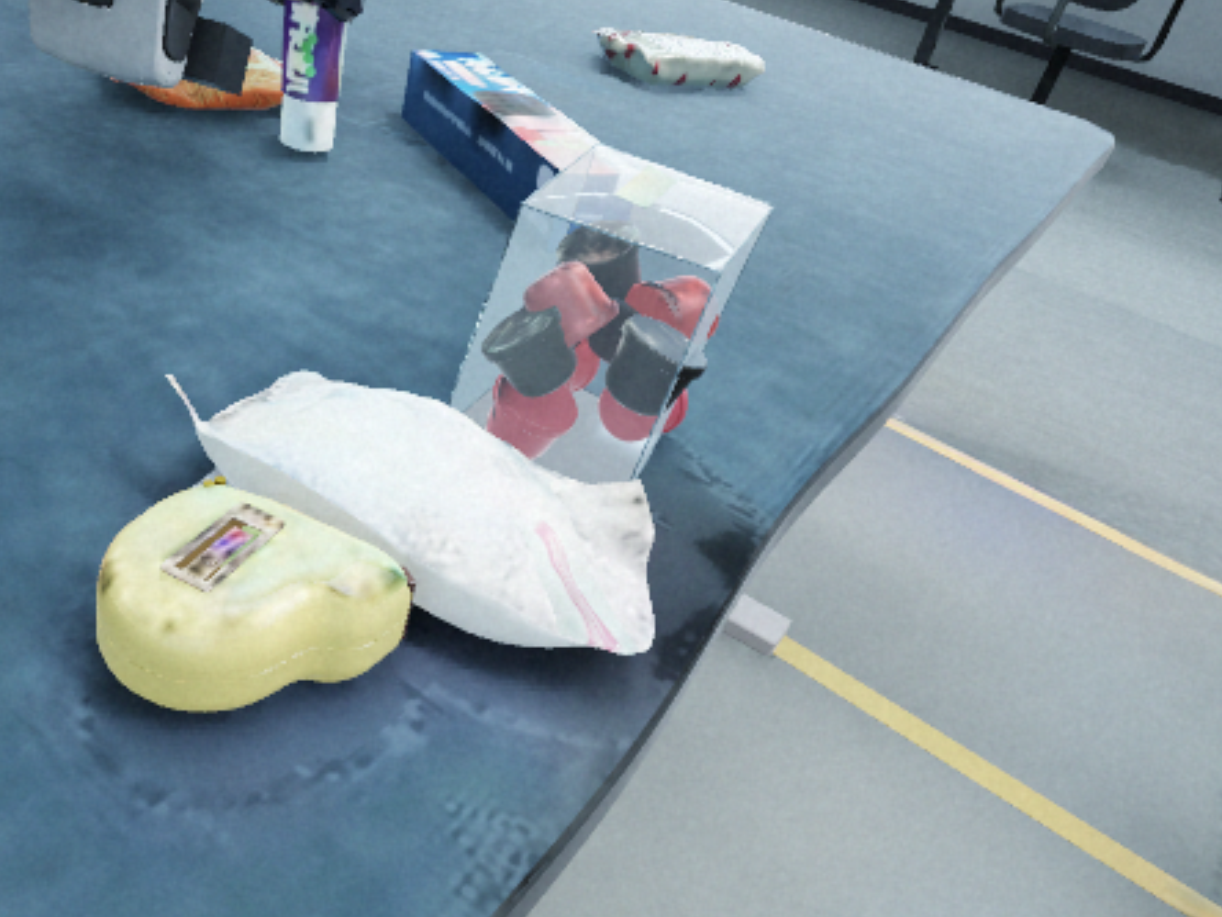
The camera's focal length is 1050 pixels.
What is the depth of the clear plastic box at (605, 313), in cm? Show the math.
Physical size ≈ 8.5 cm
Edges: (498, 269), (704, 355)
Size in pixels = √((704 − 498)² + (355 − 269)²) = 223 px
Depth = focal length × physical size ÷ size in pixels = 1050 × 8.5 ÷ 223 = 40.0 cm
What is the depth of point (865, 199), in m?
0.81
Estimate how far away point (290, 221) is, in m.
0.58
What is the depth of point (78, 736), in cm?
28.7
